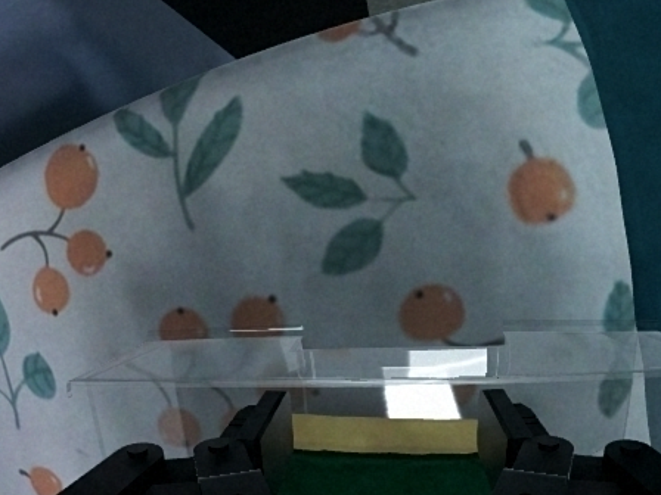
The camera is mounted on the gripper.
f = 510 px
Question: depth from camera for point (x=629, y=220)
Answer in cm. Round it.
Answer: approx. 17 centimetres

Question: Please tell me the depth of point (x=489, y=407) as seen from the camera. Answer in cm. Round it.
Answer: approx. 13 centimetres

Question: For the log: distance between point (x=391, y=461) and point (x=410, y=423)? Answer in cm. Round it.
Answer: approx. 3 centimetres

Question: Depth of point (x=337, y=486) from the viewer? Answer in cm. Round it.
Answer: approx. 16 centimetres

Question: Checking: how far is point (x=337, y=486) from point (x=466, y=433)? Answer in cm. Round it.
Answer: approx. 5 centimetres

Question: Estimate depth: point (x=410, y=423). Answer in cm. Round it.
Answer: approx. 18 centimetres

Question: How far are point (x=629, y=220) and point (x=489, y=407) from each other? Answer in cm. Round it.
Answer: approx. 10 centimetres

